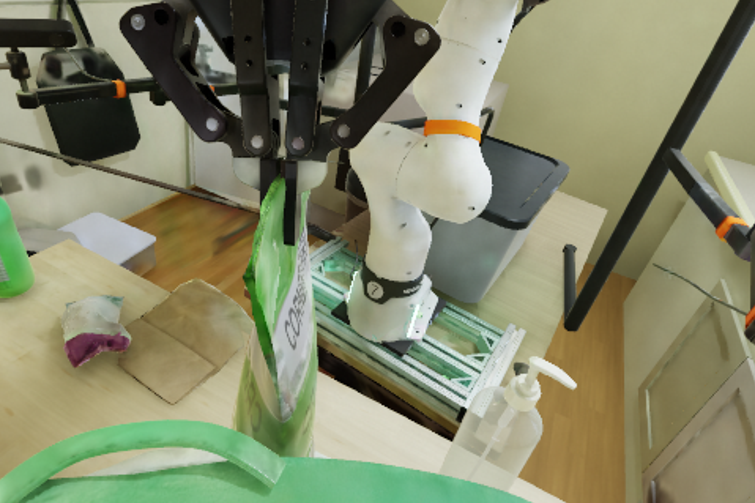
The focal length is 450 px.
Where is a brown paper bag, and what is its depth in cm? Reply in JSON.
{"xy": [197, 322], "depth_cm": 73.0}
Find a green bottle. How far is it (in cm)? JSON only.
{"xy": [2, 279], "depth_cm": 70.2}
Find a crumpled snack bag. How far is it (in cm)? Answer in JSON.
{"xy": [82, 320], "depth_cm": 63.8}
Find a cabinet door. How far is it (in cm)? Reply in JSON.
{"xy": [736, 453], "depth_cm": 107.5}
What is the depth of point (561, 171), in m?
1.161
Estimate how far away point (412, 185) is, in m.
0.698
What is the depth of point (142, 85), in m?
0.887
